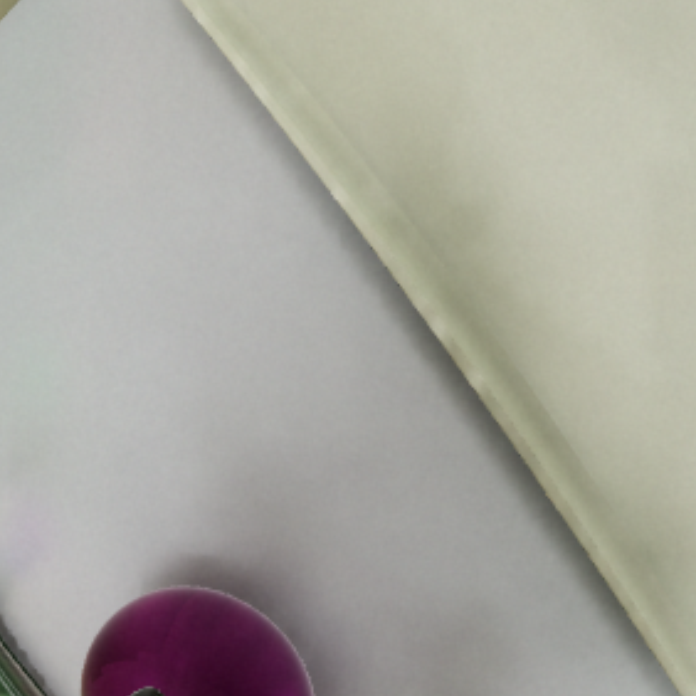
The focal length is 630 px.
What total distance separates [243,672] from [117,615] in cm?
4.3

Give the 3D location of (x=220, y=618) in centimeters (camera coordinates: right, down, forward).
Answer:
(-3.6, 7.1, 15.4)

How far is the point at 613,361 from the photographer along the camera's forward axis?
15.7 centimetres

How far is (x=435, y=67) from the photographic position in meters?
0.170

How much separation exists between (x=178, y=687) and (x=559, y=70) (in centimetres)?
19.4

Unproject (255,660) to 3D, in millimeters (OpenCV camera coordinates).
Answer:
(-26, 80, 147)

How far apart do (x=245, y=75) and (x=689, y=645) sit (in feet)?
0.696

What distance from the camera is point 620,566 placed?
0.494 feet

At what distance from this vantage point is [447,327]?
15.7 cm

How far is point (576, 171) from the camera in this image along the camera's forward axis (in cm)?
16.0

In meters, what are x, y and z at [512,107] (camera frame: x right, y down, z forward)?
(0.044, -0.069, 0.164)

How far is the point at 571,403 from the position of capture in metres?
0.160

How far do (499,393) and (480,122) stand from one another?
0.251 ft

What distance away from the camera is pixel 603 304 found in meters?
0.158

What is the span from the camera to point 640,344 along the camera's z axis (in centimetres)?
15.5

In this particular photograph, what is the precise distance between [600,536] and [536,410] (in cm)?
3.9

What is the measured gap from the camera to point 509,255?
0.165 meters
